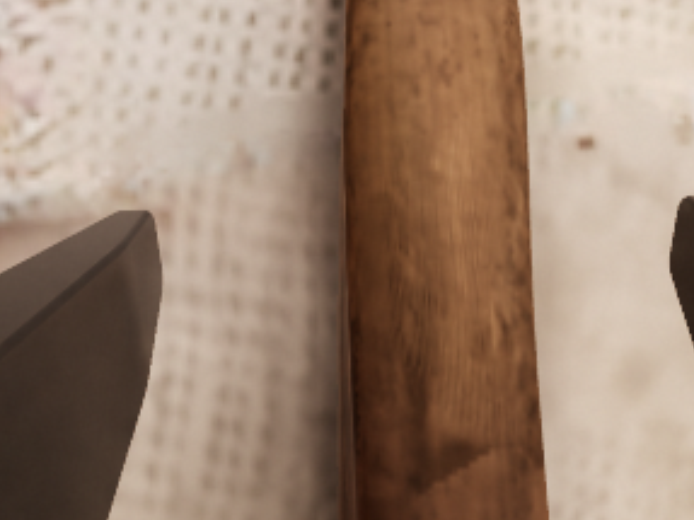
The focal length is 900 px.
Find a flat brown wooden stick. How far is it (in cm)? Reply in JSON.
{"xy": [434, 378], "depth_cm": 15.0}
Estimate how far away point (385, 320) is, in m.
0.151
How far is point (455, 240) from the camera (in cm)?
15.5
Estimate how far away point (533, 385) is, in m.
0.154
